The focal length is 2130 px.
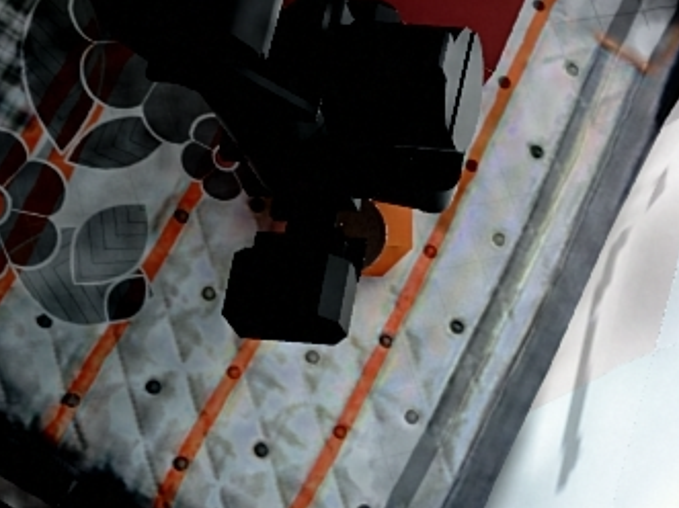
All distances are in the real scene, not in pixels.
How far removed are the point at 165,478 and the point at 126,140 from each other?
0.200m

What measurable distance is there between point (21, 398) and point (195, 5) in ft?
1.135

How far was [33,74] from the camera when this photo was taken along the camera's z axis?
48.75 inches

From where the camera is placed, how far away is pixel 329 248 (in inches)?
42.16

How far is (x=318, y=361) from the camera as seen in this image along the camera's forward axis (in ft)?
4.056

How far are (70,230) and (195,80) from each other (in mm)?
295

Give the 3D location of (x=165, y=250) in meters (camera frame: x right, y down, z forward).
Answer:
(-0.100, -0.002, 1.229)

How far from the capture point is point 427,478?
1.233 m

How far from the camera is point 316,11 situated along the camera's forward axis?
3.147 ft

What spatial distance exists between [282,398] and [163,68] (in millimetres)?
331

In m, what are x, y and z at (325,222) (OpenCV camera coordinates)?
(-0.007, -0.016, 1.077)

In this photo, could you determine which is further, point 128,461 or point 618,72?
point 618,72

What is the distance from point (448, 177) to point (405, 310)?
23.2 cm

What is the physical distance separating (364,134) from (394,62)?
44 millimetres

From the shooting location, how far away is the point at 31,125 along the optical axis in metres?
1.228

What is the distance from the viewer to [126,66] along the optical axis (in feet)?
4.122

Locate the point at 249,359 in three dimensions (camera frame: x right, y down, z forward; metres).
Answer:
(-0.052, 0.060, 1.224)

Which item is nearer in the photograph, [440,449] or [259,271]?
[259,271]

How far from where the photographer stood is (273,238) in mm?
1102

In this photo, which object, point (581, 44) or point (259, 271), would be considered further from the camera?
point (581, 44)

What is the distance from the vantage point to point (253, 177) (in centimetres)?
107.9

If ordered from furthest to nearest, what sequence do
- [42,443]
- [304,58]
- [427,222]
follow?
[427,222], [42,443], [304,58]

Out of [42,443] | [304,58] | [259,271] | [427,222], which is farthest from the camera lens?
[427,222]
